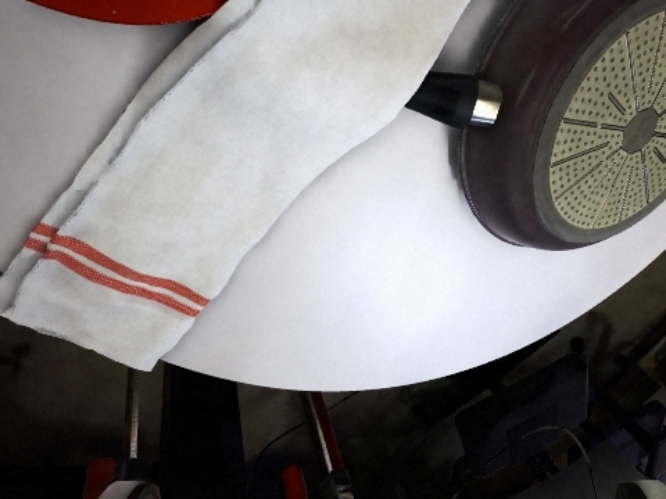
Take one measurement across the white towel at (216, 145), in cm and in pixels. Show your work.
True size ≈ 13.8 cm
Opposite edges: (147, 79), (284, 210)
Size in pixels = sqrt((284 - 147)^2 + (210 - 79)^2) = 190 px
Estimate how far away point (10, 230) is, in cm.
32.7
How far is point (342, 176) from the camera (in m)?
0.402
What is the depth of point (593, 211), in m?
0.446
